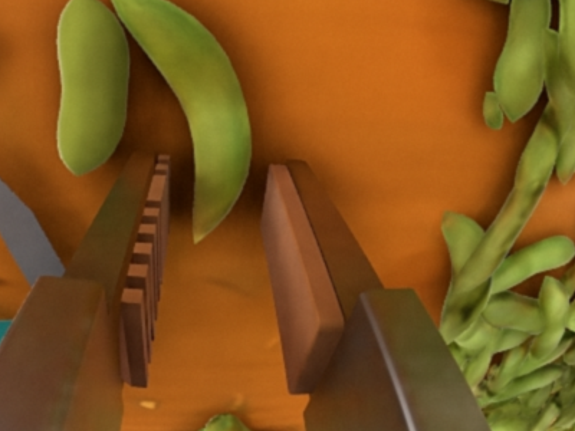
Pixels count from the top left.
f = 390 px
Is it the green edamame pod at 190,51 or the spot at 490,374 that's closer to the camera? the green edamame pod at 190,51
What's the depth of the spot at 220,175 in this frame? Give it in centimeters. 6.3 centimeters
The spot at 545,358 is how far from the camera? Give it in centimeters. 13.0 centimeters
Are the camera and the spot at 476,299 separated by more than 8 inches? no
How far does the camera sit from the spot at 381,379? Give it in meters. 0.030 meters
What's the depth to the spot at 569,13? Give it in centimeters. 5.4 centimeters
